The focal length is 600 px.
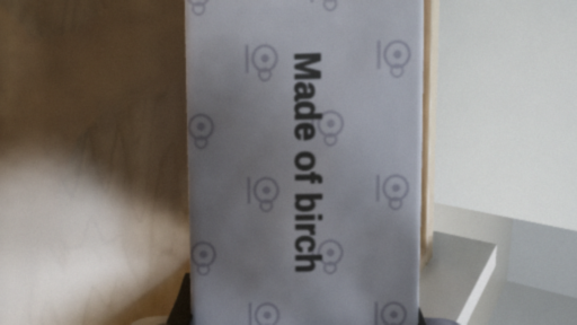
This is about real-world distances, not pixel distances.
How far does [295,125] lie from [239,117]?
0.016 meters

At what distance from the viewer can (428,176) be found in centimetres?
36.0

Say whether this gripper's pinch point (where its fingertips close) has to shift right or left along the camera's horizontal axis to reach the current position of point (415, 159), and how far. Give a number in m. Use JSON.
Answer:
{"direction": "right", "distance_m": 0.033}

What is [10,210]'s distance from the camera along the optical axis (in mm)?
224

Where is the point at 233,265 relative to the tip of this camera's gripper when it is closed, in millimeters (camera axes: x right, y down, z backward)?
(-18, -17, 40)

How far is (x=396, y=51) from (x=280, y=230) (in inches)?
2.33

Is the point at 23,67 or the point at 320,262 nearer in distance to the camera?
the point at 320,262

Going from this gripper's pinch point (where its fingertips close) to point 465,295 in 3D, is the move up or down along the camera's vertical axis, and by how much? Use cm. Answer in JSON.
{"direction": "down", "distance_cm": 3.1}

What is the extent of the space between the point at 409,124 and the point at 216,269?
0.224 feet

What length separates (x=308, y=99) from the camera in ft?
0.547

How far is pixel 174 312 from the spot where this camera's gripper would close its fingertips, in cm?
5.1

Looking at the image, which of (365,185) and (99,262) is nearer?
(365,185)

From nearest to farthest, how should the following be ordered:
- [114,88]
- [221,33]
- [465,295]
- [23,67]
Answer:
[221,33] → [23,67] → [114,88] → [465,295]

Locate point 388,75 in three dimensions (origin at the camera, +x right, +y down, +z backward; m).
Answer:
(0.027, -0.024, -0.164)

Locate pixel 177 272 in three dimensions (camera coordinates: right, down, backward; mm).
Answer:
(-58, 57, -314)

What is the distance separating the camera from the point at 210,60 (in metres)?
0.168

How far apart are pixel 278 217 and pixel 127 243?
13.2 cm

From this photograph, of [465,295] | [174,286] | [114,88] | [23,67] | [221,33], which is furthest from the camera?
[465,295]

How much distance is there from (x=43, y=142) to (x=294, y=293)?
0.397 ft

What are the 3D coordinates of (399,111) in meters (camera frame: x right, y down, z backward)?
(0.030, -0.014, -0.165)

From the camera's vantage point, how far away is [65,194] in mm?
245

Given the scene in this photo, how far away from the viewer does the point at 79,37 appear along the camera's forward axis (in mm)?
239

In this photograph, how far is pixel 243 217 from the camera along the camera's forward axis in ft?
0.564

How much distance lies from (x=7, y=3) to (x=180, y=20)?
0.296 feet

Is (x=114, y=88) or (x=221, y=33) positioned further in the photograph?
(x=114, y=88)

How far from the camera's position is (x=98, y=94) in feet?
0.824

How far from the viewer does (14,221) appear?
226mm
